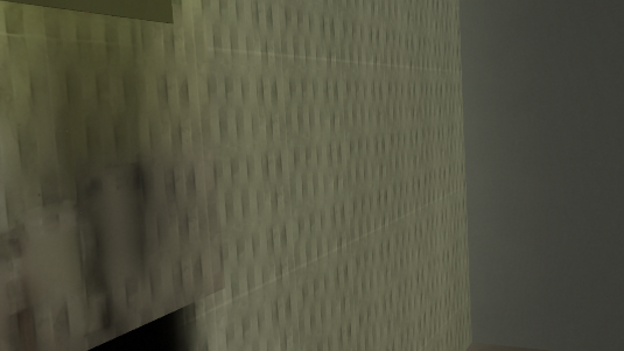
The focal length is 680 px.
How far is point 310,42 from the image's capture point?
75.77 inches

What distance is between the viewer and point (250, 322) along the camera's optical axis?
1.620 m

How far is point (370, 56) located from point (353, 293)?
79.8 cm

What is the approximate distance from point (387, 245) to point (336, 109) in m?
0.623

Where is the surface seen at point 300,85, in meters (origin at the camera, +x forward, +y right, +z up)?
(1.865, -0.032, 0.246)

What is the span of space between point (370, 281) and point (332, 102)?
0.645 m

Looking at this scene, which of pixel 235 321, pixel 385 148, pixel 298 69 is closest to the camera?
pixel 235 321

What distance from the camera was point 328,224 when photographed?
2.013 meters

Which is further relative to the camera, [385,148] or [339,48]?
[385,148]

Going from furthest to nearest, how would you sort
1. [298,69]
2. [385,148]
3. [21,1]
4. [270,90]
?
1. [385,148]
2. [298,69]
3. [270,90]
4. [21,1]

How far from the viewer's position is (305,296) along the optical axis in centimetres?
187.5

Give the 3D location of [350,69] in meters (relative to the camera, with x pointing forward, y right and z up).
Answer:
(2.172, 0.122, 0.338)

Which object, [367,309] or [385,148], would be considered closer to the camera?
[367,309]

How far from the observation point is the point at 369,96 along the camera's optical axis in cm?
231.0

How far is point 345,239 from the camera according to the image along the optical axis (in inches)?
83.63

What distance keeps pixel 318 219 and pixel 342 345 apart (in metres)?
0.425

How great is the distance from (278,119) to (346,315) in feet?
2.358

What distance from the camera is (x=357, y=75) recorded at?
2.222 meters

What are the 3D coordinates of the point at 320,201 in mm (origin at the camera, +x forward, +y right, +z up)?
(1966, 24, -74)

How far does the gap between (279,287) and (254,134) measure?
15.91 inches

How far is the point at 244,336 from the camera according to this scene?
62.86 inches

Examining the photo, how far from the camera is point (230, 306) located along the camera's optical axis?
1.546 m
